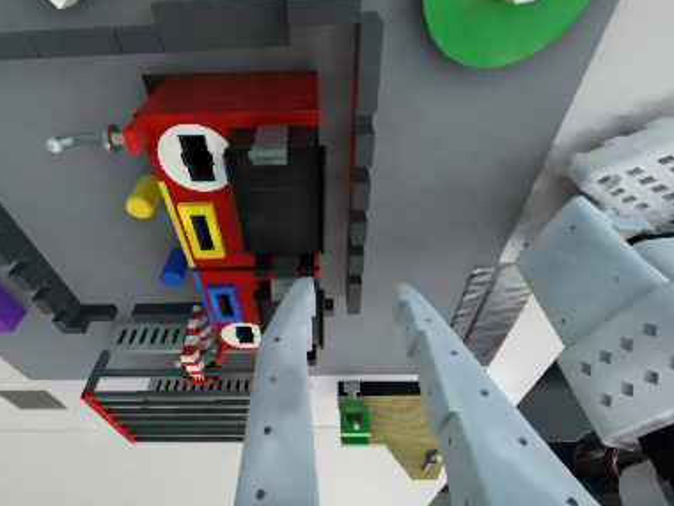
Would moving the gripper 6 cm in its pointing direction leave it still before the green block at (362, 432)? Yes or no?
no

Looking down from my wrist, is the yellow drawer at (148, 197) off to my left? Yes or no?
yes

Check whether the slatted metal rack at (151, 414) sits less than 50 cm away from the jaw tips. Yes or no?
yes

Relative to where the hand is now, is the long red box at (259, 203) left or right?
left

Am I to the right of the green block, meaning I should slide left? Yes or no?
no

Which way is the spot at pixel (437, 169) from the gripper, left or right?
right

Under 3.3 cm from my fingertips to the spot at pixel (330, 155)? Yes or no?
no

